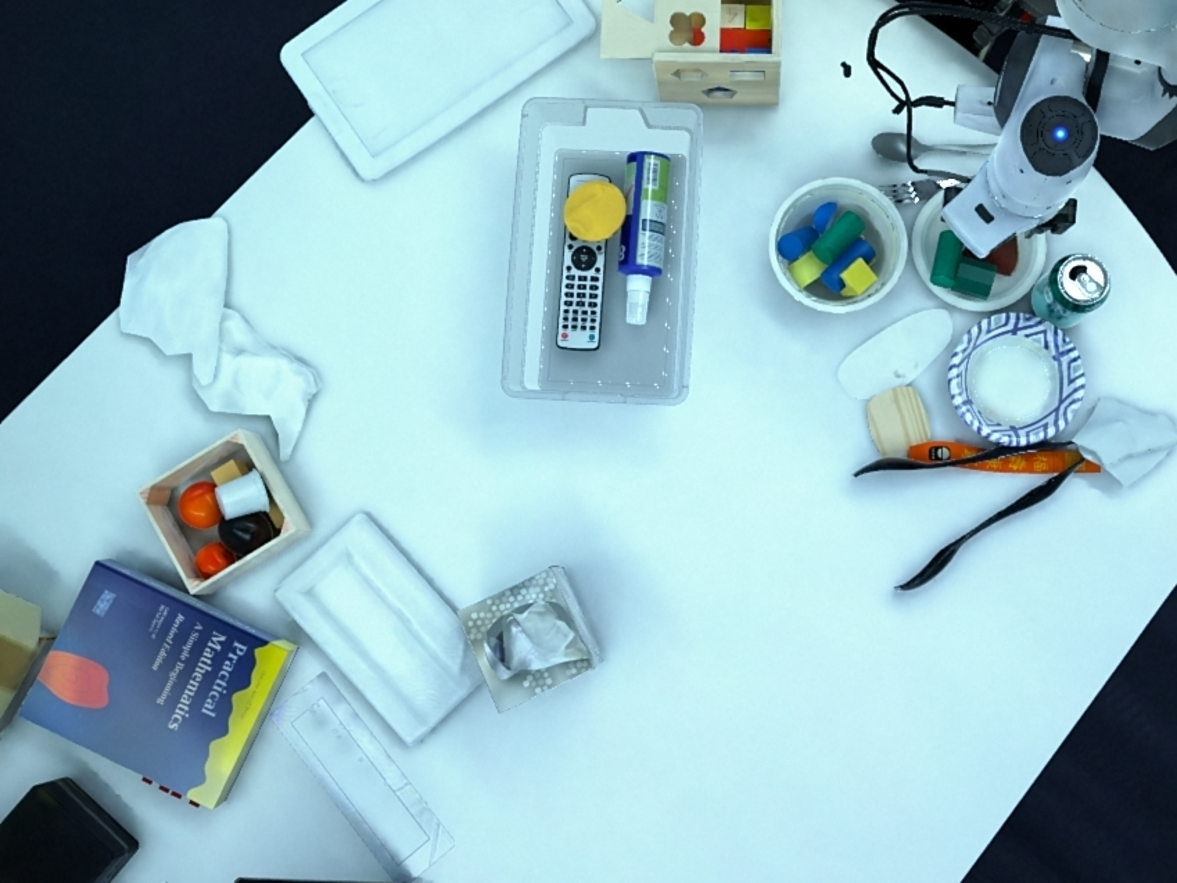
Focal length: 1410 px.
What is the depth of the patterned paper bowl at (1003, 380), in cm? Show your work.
True span ≈ 15.0 cm
Edges: (967, 330), (1064, 427)
Span in the image = √((1064 - 967)² + (427 - 330)²) = 137 px
Distance = focal length × true span / span in the image = 1410 × 15.0 / 137 = 154.4 cm
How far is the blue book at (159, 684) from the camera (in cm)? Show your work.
True span ≈ 24.6 cm
Edges: (58, 636), (258, 731)
Span in the image = √((258 - 58)² + (731 - 636)²) = 221 px
Distance = focal length × true span / span in the image = 1410 × 24.6 / 221 = 157.0 cm
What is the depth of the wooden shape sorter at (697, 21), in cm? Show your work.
True span ≈ 19.6 cm
Edges: (601, 20), (781, 23)
Span in the image = √((781 - 601)² + (23 - 20)²) = 180 px
Distance = focal length × true span / span in the image = 1410 × 19.6 / 180 = 153.5 cm
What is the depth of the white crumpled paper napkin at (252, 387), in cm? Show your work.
True span ≈ 8.9 cm
Edges: (235, 412), (280, 349)
Span in the image = √((280 - 235)² + (412 - 349)²) = 77 px
Distance = focal length × true span / span in the image = 1410 × 8.9 / 77 = 163.0 cm
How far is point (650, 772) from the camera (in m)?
1.543
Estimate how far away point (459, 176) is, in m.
1.656
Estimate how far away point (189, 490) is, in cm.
155.9
